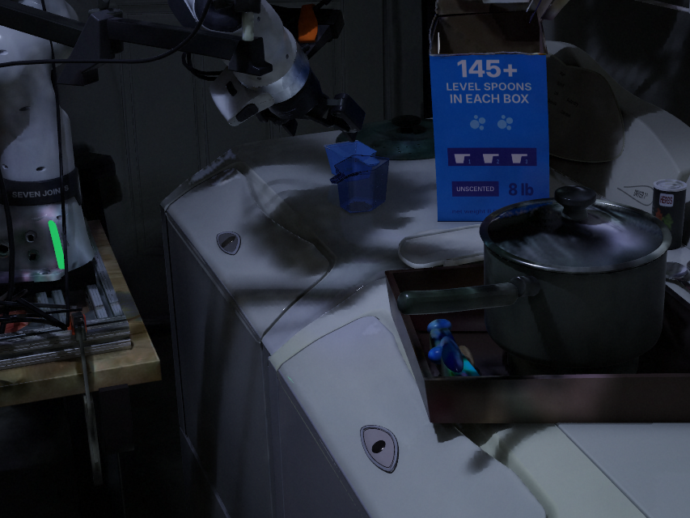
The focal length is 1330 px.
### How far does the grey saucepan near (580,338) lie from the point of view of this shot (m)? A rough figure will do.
approx. 1.3 metres

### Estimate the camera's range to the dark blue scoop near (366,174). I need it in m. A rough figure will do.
approx. 1.9 metres

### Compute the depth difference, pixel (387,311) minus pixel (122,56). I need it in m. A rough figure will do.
approx. -2.0 metres

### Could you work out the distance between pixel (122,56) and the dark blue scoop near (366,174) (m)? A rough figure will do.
approx. 1.9 metres

